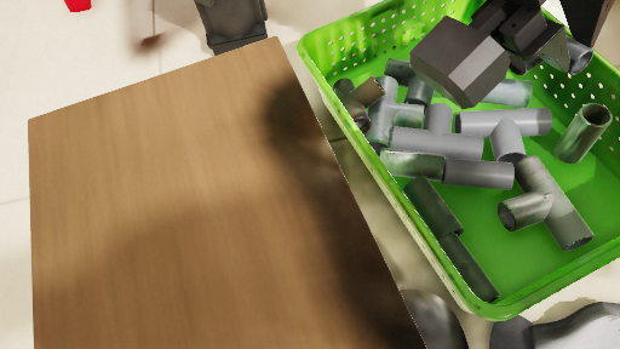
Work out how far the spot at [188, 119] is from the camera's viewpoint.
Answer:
About 299 mm
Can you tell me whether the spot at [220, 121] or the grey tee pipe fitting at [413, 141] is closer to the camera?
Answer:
The spot at [220, 121]
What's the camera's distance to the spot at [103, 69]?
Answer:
About 502 mm
